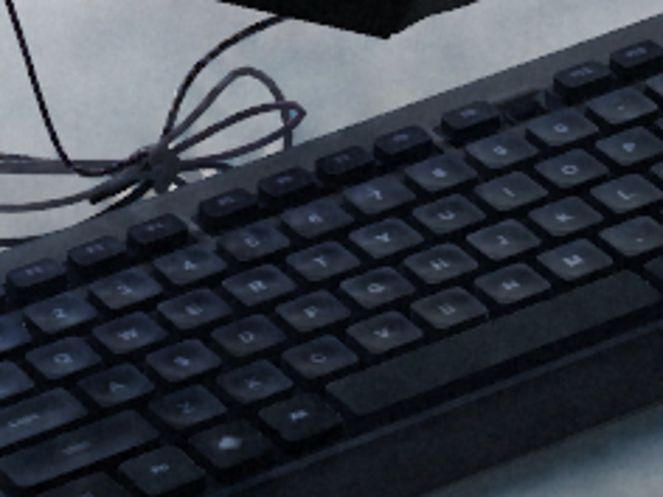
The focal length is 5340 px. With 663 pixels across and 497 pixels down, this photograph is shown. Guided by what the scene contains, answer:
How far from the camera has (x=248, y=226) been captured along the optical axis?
4.563ft

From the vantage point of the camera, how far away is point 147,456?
4.276 ft

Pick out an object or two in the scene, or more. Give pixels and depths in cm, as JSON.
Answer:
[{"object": "thin cable", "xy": [161, 164], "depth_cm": 143.2}]

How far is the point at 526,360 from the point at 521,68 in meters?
0.148

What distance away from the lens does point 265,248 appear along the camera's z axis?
1382 mm

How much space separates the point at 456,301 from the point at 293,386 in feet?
0.167

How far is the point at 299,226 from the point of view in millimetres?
1390

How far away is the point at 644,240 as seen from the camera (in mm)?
1375

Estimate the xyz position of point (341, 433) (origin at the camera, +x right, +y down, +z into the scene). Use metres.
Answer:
(0.002, 0.046, 1.312)

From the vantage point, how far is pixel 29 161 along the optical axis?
1.439m

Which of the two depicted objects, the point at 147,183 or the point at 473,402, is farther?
the point at 147,183

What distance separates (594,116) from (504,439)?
146mm

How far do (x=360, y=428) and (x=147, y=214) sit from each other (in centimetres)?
12.0

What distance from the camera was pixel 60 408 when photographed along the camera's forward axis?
1.324 metres

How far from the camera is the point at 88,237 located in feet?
4.591

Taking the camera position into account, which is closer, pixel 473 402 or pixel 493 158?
pixel 473 402

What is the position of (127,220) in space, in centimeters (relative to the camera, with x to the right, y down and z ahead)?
(-5.4, -0.7, 140.5)
